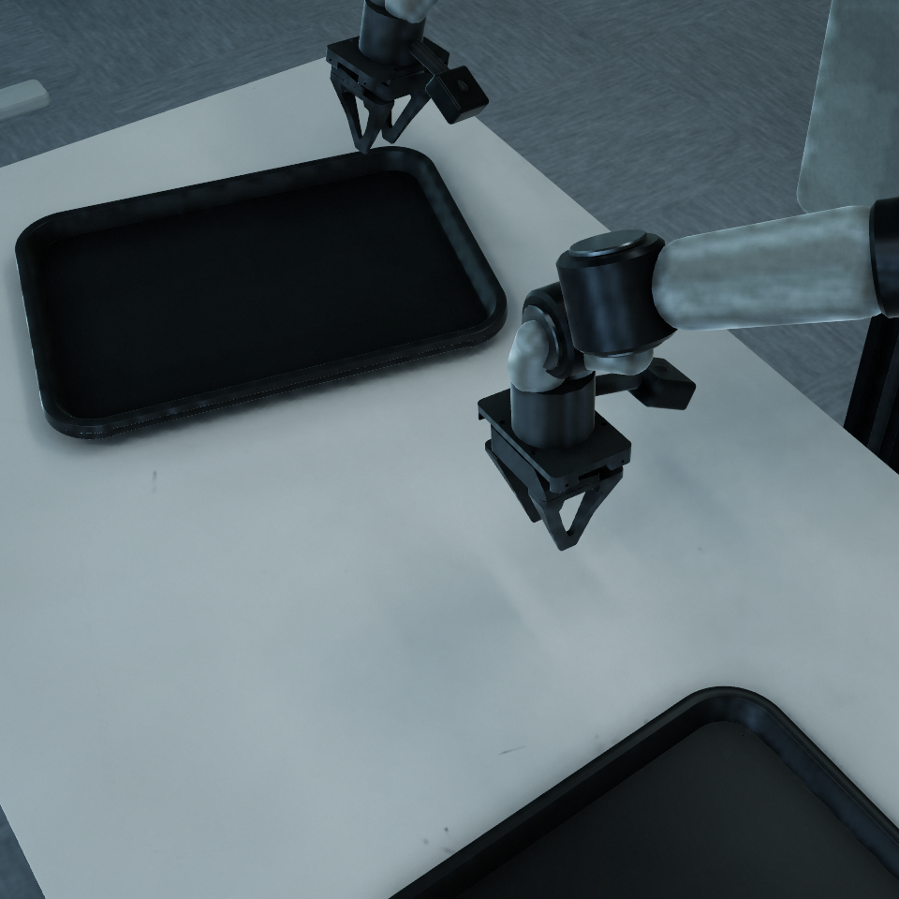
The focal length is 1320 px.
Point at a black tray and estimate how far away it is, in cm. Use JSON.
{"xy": [111, 302], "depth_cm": 122.4}
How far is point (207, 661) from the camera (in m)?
0.974
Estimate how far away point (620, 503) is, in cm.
108.6
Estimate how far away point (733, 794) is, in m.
0.906
